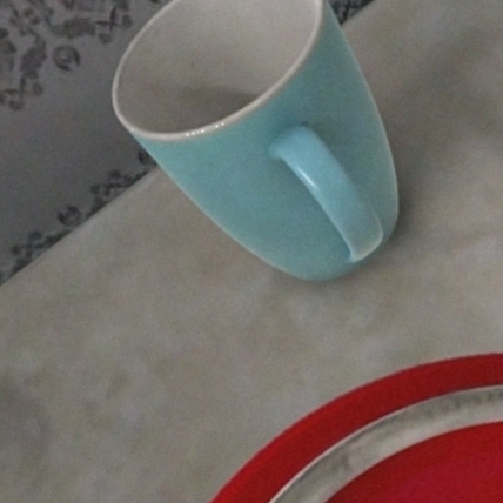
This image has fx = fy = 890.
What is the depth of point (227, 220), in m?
0.324
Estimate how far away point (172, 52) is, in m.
0.335
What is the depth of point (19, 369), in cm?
41.6
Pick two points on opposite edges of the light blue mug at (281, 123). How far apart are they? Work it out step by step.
Actual size ≈ 7.6 cm
Opposite edges: (172, 178), (366, 81)
Size in pixels = √((366 − 172)² + (178 − 81)²) = 217 px
